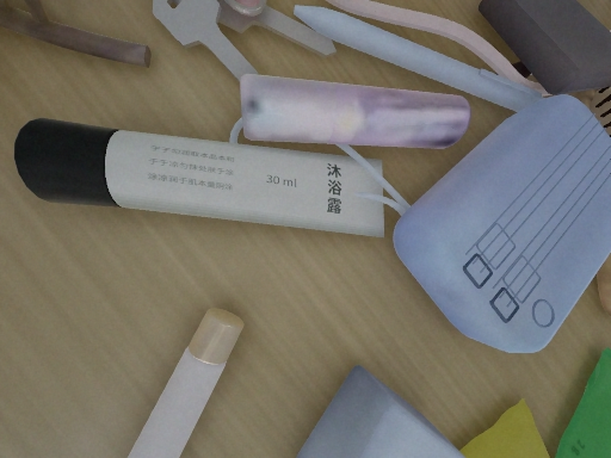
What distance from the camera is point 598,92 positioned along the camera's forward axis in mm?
117

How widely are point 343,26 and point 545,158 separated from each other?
101 millimetres

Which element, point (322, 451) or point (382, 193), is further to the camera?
point (382, 193)

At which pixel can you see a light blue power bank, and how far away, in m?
[505,265], 0.075 m

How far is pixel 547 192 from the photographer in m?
0.083

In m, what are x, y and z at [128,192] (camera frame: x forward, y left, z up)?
(0.062, 0.051, 0.010)

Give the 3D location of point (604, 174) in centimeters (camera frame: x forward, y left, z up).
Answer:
(9.1, -12.6, 2.3)

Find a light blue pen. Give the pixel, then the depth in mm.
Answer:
[446,74], 108 mm

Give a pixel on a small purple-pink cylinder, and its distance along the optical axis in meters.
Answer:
[432, 116], 0.085 meters

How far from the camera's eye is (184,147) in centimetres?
6.6

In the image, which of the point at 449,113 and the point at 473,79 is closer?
the point at 449,113

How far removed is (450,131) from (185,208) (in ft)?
0.349

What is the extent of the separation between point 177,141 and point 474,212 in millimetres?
102

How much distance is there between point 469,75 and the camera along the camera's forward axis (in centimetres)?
10.8

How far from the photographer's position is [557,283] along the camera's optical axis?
79 millimetres

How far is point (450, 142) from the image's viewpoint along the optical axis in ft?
0.311

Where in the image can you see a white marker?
(173,407)

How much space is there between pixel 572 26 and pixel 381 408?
19.9 centimetres

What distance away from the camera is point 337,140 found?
0.284 feet

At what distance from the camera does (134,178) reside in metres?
0.061
